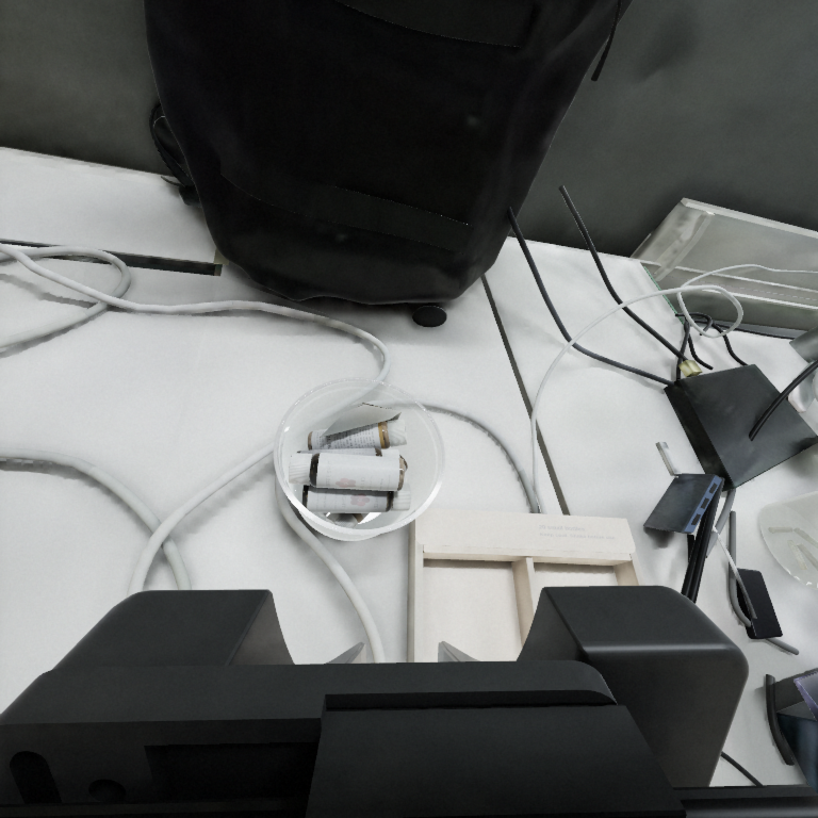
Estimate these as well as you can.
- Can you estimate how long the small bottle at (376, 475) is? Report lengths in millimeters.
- About 64 mm.
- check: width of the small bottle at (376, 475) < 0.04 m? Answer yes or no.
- Yes.
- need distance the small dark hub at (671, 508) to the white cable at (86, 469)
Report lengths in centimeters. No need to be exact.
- About 51 cm.
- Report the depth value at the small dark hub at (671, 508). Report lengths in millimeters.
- About 357 mm.
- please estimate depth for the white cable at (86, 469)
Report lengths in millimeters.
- About 237 mm.
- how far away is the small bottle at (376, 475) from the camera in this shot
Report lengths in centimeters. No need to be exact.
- About 24 cm.
